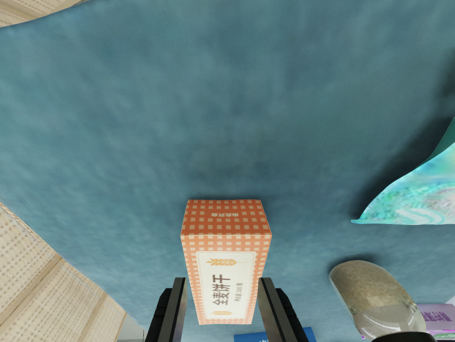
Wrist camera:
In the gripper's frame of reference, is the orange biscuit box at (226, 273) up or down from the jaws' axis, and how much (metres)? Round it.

0.06 metres down.

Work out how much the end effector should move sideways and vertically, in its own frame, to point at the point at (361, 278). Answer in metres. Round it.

0.20 metres to the right, then 0.10 metres down.

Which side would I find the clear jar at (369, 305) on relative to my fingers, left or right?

Right.

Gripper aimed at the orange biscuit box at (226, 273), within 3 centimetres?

No.

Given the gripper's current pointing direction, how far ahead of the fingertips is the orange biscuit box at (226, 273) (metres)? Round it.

0.07 metres.

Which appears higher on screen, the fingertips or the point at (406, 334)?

The fingertips.

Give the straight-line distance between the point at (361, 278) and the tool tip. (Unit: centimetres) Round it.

24 centimetres.

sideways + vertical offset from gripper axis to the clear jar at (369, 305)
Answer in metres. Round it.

0.19 metres to the right, then 0.11 metres down.

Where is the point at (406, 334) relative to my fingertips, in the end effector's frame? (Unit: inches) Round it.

8 inches to the right, then 5 inches down, then 2 inches forward.

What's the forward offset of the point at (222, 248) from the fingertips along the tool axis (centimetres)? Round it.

6 centimetres.

